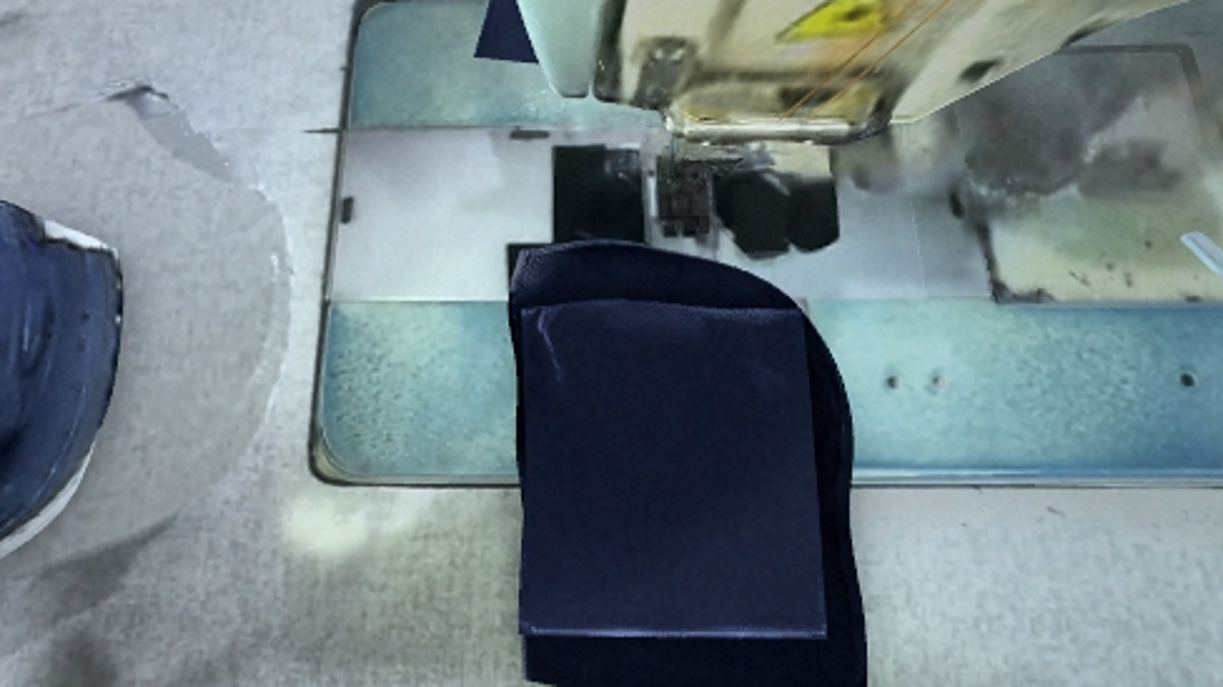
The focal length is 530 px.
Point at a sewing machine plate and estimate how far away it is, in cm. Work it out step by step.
Location: (454, 229)
Edges: (338, 217), (648, 213)
Apparent size = sqrt((648 - 338)^2 + (217 - 213)^2) = 310 px
True size: about 10.8 cm
Distance from the camera = focal length * true size / apparent size = 530 * 10.8 / 310 = 18.5 cm
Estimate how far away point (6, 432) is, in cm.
15.3
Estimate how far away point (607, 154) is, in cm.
18.9
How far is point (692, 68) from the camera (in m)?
0.09
